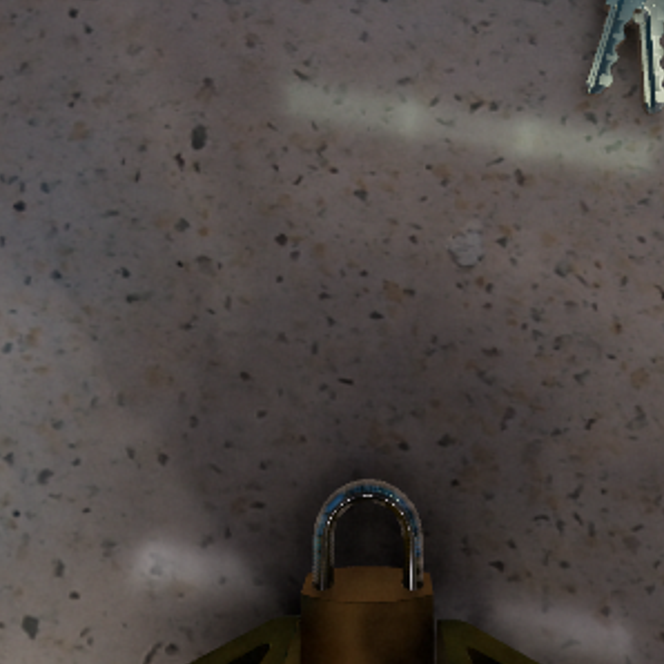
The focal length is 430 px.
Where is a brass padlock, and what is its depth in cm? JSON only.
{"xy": [364, 658], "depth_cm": 7.4}
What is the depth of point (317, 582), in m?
0.079
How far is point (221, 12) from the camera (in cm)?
9.7
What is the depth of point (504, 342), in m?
0.091
